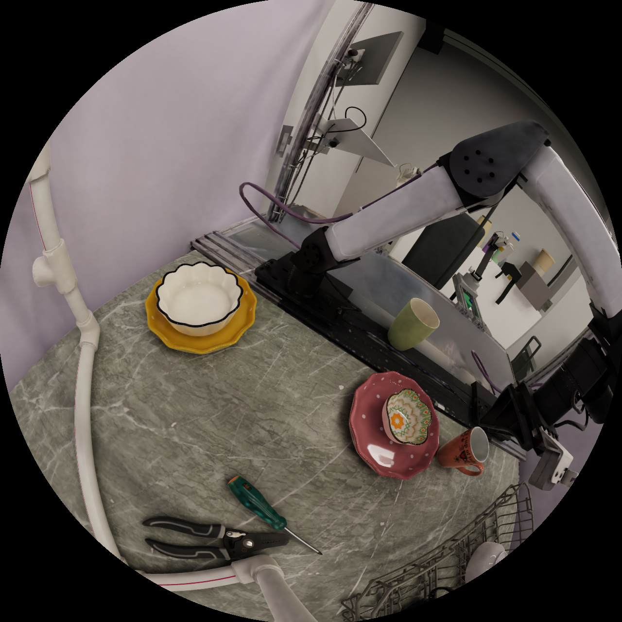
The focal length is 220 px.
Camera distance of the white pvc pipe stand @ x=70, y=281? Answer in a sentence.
The depth is 14.6cm.
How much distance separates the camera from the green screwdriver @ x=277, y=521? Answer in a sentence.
It's about 16.4cm away.
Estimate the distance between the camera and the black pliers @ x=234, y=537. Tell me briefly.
13.9cm or so.
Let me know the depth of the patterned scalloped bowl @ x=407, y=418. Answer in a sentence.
It's about 31.9cm away.
